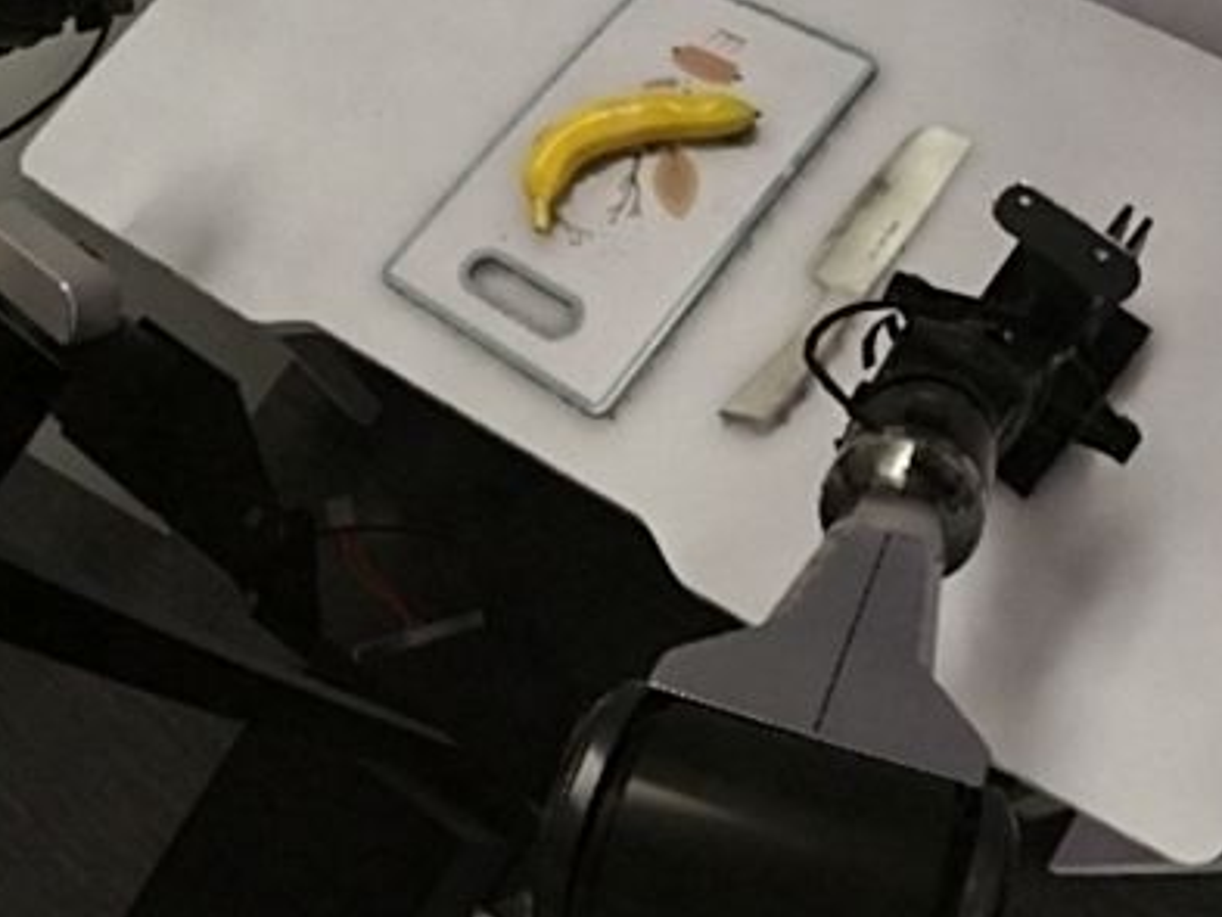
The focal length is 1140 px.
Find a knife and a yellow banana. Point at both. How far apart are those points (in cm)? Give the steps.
Knife: pixel (897, 188), depth ≈ 81.5 cm
Yellow banana: pixel (722, 110), depth ≈ 81.0 cm
Difference across the image ≈ 14.0 cm
Depth difference = 81.5 - 81.0 = 0.5 cm
Total distance = √(difference across the image² + depth difference²) = √(14.0² + 0.5²) = 14.0 cm
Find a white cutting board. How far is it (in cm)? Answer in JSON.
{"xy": [607, 247], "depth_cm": 81.6}
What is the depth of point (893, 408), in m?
0.389
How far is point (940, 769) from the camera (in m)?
0.239
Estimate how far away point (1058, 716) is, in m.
0.668
